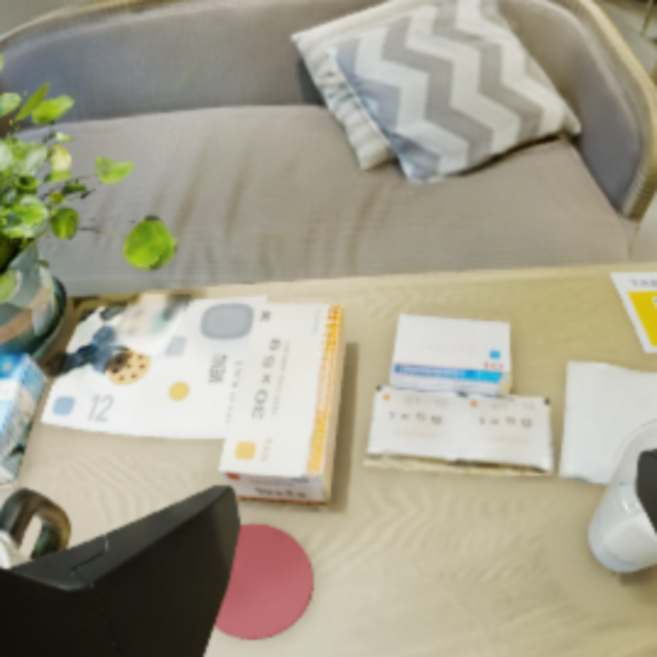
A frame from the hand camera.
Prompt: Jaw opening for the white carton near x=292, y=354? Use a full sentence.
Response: The white carton near x=292, y=354 is approximately 3.1 inches in width.

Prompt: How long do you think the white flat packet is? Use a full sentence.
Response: The length of the white flat packet is about 5.9 inches.

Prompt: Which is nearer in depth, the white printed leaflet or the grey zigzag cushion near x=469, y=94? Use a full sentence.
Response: Of the white printed leaflet and the grey zigzag cushion near x=469, y=94, the camera is closer to the white printed leaflet.

